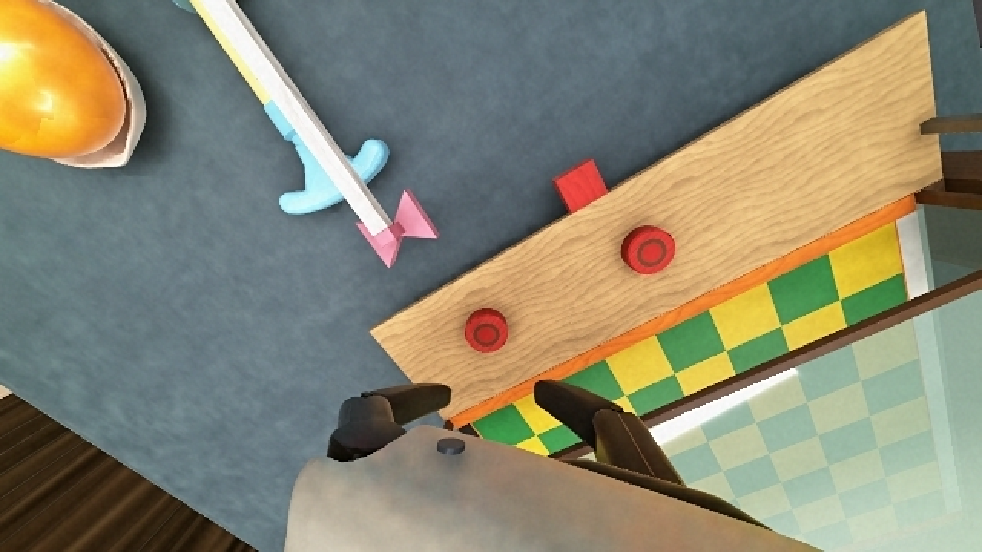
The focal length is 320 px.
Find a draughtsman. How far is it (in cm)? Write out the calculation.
Location: (487, 339)
Opposite edges: (486, 308), (486, 352)
Size in pixels = 352 - 308 = 44 px
Actual size: about 2.7 cm
Distance = focal length * actual size / size in pixels = 320 * 2.7 / 44 = 19.6 cm
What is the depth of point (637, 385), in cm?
21.8
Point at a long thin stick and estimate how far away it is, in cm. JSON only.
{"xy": [227, 20], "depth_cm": 11.5}
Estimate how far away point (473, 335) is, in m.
0.192
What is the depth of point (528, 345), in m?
0.207
